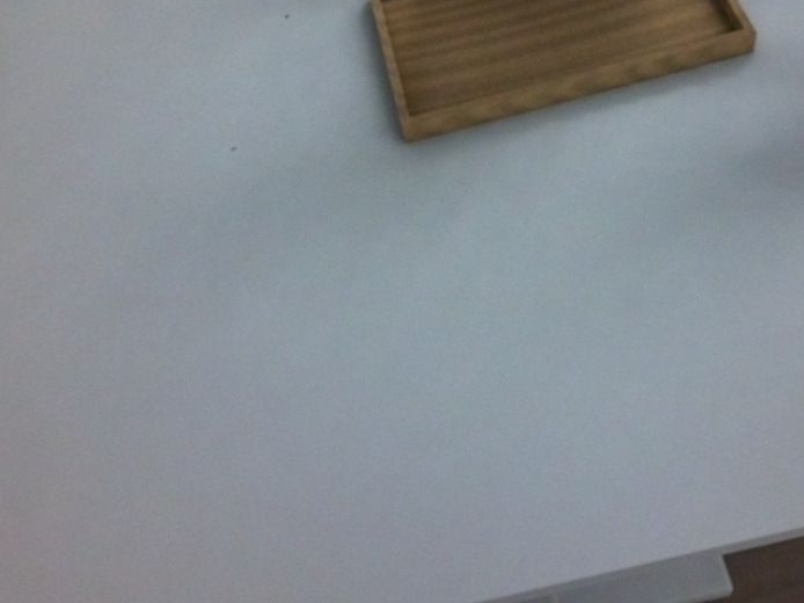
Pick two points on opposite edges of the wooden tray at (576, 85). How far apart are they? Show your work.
Real size ≈ 30.4 cm
Edges: (411, 129), (747, 41)
Apparent size = √((747 - 411)² + (129 - 41)²) = 347 px
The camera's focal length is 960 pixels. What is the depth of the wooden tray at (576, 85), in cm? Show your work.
Distance from the camera = focal length × real size / apparent size = 960 × 30.4 / 347 = 84.1 cm
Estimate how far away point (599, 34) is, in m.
0.89
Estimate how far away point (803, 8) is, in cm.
88.0
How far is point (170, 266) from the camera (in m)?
0.82
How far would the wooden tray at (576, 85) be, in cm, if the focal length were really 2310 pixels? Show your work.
Distance from the camera = focal length × real size / apparent size = 2310 × 30.4 / 347 = 202.4 cm
